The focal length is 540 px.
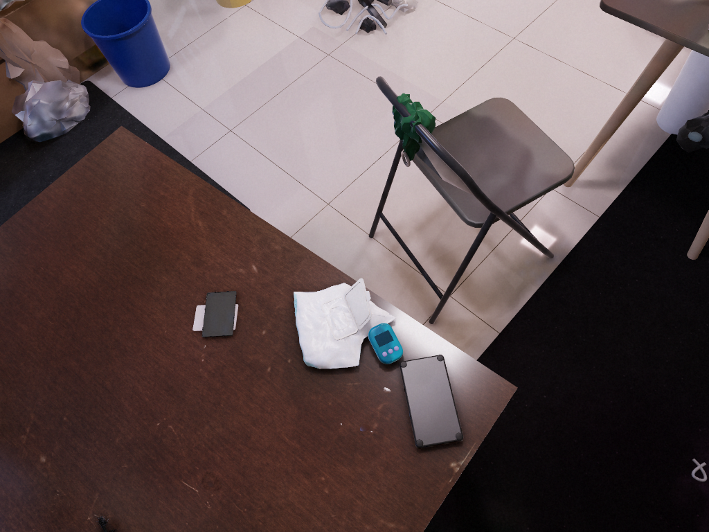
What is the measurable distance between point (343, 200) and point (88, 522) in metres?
1.435

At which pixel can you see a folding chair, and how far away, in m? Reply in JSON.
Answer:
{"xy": [469, 165], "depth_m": 1.570}

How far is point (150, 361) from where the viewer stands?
104.1 centimetres

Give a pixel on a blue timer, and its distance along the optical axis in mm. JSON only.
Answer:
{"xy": [378, 336], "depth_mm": 990}

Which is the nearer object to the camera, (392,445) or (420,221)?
(392,445)

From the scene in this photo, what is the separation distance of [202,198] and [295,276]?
1.016 feet

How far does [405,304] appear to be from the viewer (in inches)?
73.31

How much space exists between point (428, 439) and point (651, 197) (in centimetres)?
154.0

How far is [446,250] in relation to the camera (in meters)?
1.952

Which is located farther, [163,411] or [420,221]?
[420,221]

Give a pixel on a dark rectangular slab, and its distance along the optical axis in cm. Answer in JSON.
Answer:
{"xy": [217, 314], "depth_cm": 107.3}

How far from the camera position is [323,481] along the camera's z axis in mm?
908

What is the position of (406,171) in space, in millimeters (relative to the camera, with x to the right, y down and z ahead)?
(208, -377, 2142)

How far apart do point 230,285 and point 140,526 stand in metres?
0.459

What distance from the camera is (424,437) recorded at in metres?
0.915

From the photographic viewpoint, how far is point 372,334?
3.252 feet

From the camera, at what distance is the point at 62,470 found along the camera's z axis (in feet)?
3.133

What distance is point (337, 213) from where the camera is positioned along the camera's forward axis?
2074 mm

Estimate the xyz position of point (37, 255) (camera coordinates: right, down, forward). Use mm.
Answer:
(-701, -22, 1187)

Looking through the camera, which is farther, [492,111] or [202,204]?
[492,111]

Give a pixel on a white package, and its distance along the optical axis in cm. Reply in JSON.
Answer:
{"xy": [338, 314], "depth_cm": 102.2}
